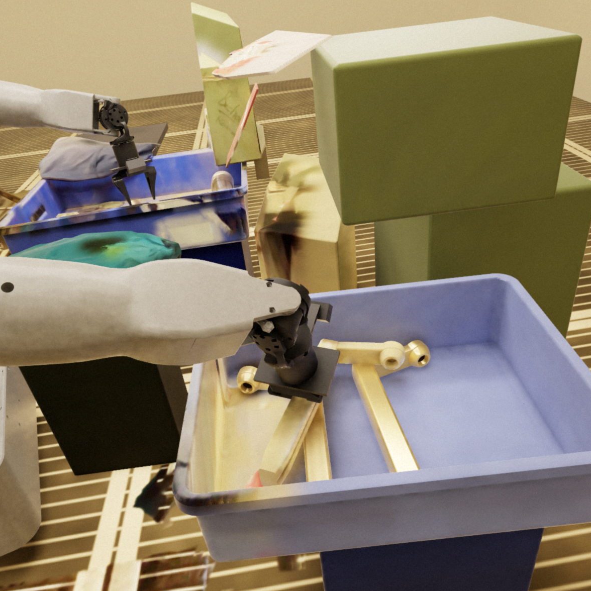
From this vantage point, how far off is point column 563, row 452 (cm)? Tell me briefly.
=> That's 69.5 centimetres.
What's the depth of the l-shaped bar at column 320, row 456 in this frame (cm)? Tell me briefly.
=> I'd estimate 69.3 centimetres.
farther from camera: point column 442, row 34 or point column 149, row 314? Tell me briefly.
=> Point column 442, row 34, by depth.
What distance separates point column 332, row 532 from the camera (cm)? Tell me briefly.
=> Maybe 59.6 centimetres.
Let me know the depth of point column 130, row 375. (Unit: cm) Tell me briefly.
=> I'd estimate 104.4 centimetres.
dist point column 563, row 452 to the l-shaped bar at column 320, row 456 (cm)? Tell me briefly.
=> They're about 32.1 centimetres apart.
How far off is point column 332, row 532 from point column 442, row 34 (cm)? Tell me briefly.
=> roughly 77.5 centimetres
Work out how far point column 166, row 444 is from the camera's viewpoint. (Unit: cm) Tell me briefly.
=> 116.2 centimetres, roughly.
